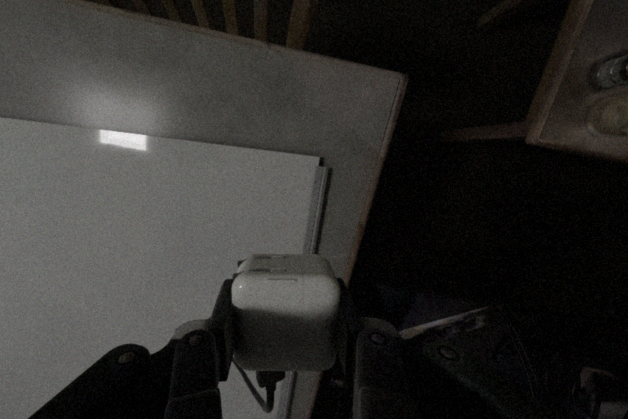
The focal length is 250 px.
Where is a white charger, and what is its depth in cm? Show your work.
Pixel: (288, 333)
Edges: (232, 312), (337, 312)
Size in the image = 337 - 232 = 105 px
Real size: about 4.3 cm
Distance = focal length * real size / size in the image = 250 * 4.3 / 105 = 10.2 cm
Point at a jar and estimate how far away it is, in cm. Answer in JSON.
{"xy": [622, 70], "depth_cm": 59.2}
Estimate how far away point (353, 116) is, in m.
0.365
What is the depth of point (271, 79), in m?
0.356
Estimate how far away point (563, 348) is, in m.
0.458
